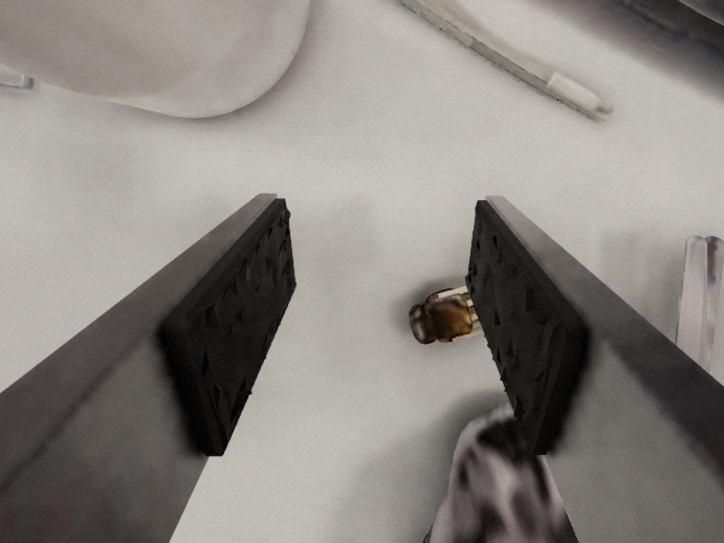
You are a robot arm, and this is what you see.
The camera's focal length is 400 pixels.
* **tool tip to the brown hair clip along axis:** 2.7 cm
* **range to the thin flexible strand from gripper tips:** 9.3 cm
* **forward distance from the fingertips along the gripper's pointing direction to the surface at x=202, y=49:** 1.9 cm
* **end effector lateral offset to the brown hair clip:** Right: 1.7 cm
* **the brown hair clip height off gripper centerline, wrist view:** Down: 3.6 cm
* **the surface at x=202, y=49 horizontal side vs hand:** Left
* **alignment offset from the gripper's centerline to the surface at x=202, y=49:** Left: 4.0 cm / up: 4.0 cm
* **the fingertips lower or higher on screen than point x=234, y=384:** Higher
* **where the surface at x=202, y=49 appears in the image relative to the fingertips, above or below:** Above
